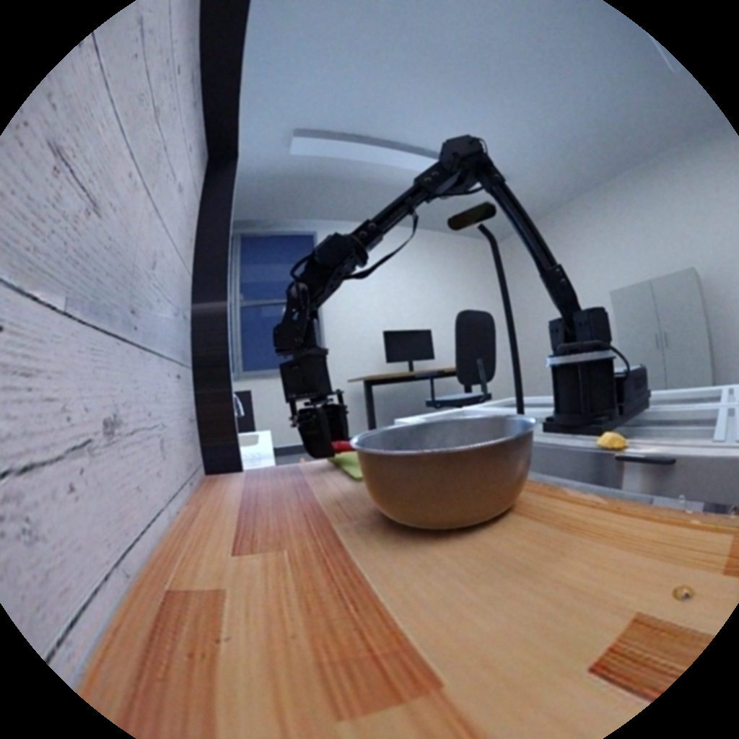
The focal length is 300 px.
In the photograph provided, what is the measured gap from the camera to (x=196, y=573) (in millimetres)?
104

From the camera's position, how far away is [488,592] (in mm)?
84

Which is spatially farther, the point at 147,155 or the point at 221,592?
the point at 147,155

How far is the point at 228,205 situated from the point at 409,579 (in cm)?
41.6

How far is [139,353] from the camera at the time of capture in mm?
152

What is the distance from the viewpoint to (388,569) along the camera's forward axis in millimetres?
113

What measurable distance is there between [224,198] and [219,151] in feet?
0.273

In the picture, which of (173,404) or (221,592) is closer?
(221,592)

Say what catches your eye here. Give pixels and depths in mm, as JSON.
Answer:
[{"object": "metal bowl", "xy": [453, 454], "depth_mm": 129}]

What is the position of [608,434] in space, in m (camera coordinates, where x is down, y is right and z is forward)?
(0.063, 0.234, 0.226)

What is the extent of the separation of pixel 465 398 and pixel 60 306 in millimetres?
2192

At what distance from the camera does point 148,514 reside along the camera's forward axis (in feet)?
0.417

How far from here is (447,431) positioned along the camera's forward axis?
23.8 centimetres

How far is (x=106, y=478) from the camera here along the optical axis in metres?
0.093

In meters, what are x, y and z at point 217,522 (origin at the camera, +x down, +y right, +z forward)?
(0.103, -0.103, 0.168)

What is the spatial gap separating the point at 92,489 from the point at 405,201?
14.69 inches

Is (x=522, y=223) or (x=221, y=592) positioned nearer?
(x=221, y=592)

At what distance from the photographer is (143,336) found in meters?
0.159
